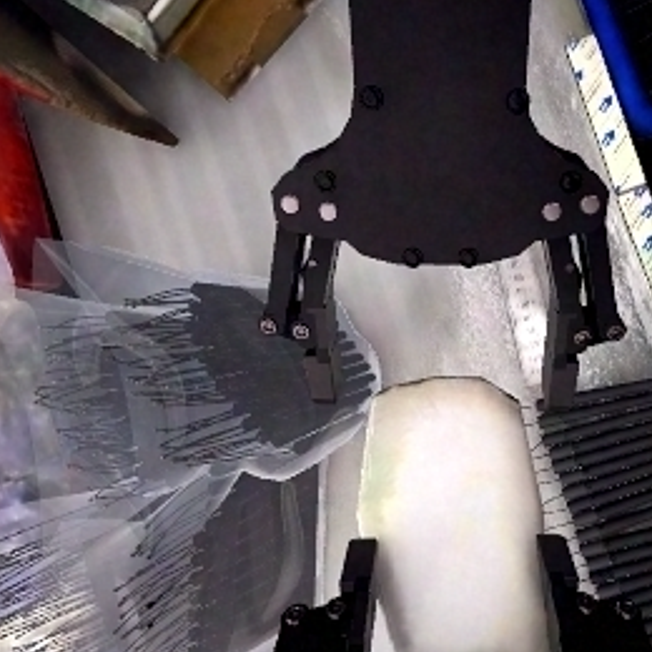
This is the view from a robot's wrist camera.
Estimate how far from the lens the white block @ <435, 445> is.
7.7 inches

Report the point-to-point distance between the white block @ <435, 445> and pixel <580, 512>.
10.2 inches

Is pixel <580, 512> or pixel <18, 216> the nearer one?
pixel <580, 512>

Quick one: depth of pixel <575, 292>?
6.4 inches

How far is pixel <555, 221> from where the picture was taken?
6.0 inches

